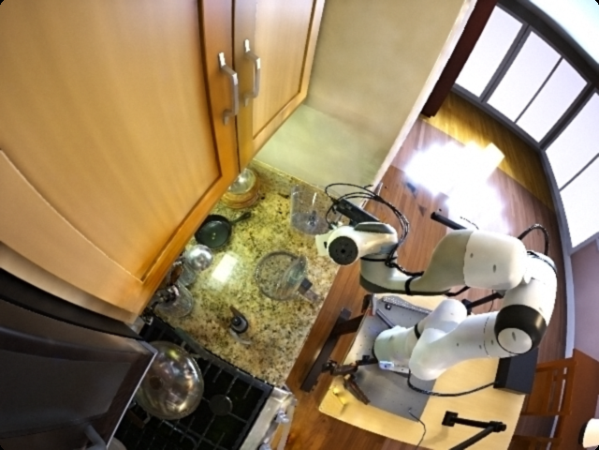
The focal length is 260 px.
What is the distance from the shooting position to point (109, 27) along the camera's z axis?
12.9cm

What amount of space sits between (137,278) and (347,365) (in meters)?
0.798

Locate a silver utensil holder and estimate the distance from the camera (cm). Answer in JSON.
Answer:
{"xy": [182, 303], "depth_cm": 76.1}

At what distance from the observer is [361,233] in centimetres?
59.6

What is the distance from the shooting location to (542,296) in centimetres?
27.9

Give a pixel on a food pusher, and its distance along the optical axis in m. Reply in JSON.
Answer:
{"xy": [288, 276], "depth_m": 0.833}

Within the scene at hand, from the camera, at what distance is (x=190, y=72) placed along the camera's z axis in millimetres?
263

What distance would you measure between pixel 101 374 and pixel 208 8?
0.441 m

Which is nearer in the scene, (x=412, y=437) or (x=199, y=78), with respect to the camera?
(x=199, y=78)

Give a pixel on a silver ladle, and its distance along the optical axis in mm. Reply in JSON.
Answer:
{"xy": [203, 257], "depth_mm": 724}

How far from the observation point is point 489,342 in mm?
396

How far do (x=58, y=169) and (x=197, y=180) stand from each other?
0.867 feet

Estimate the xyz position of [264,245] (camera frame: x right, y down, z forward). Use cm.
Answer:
(-14.2, 8.1, 102.6)

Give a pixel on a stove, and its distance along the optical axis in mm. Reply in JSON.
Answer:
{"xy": [233, 372], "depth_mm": 758}

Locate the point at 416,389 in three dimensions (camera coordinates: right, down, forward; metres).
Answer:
(0.473, 0.661, 0.808)

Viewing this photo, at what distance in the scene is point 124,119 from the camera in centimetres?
20.8

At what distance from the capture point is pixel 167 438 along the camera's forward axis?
23.68 inches

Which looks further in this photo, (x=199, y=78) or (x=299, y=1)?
(x=299, y=1)

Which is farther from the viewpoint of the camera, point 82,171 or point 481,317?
point 481,317

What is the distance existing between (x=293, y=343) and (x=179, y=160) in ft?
2.460

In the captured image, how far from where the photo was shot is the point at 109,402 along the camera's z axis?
22.0 centimetres
